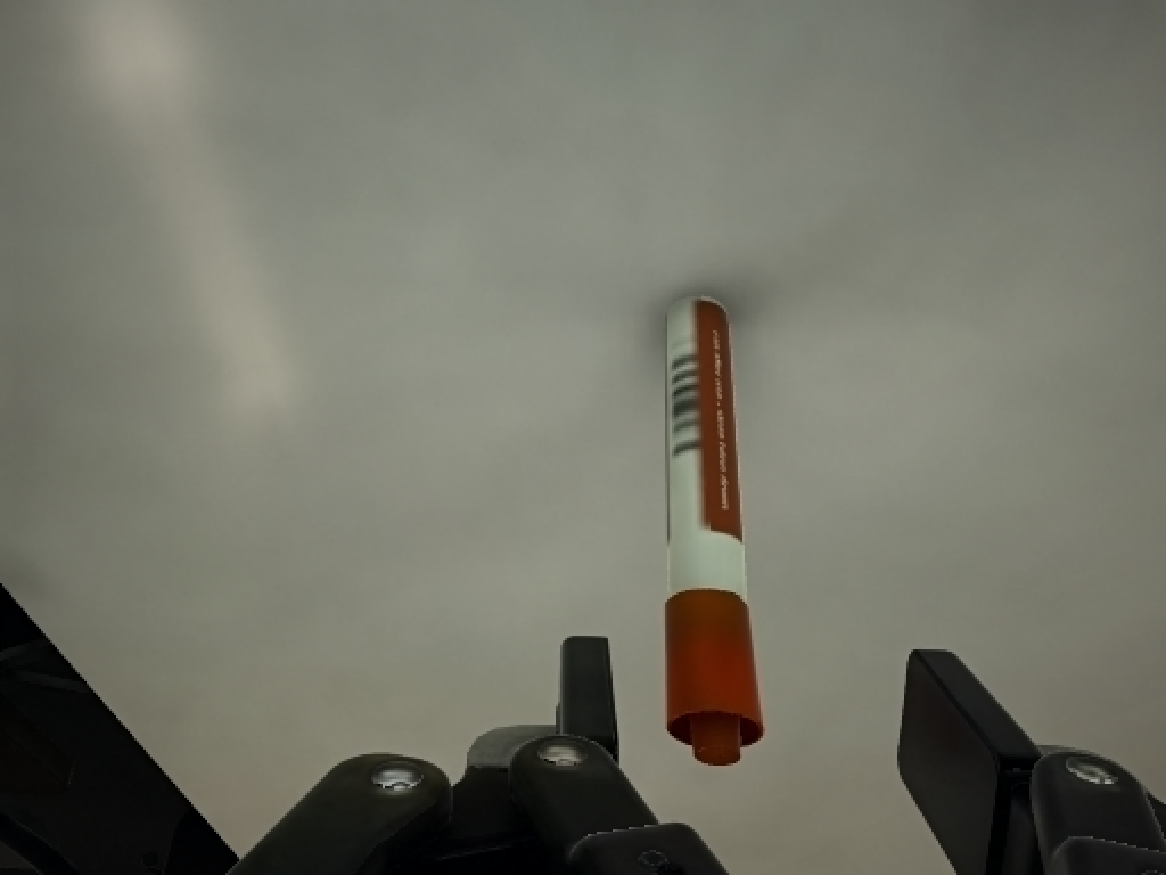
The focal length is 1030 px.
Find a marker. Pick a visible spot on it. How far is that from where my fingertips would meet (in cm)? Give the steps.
Where the fingertips would meet: pixel (750, 692), depth ~ 16.7 cm
Marker: pixel (713, 513), depth ~ 22.7 cm
Forward = object depth - fingertip depth = 22.7 - 16.7 = 6.0 cm
Right of the fingertips ~ 0.2 cm
Down from the fingertips ~ -2.4 cm
Straight-line distance = sqrt(forward**2 + right**2 + down**2) = sqrt(6.0**2 + 0.2**2 + (-2.4)**2) = 6.5 cm
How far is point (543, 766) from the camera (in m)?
0.113
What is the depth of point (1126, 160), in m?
0.230
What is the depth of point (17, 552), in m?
0.389
